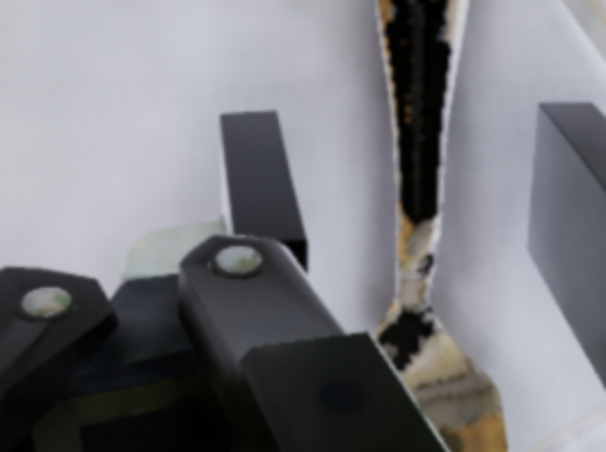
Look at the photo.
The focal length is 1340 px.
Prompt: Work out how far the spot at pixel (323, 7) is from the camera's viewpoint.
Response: 0.177 m.

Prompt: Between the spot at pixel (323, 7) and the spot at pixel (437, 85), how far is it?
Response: 0.018 m.

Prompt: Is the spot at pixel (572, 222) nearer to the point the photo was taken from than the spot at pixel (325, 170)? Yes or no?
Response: Yes.

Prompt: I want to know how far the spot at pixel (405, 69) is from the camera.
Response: 0.176 m.

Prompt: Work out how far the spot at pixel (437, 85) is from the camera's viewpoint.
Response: 0.177 m.

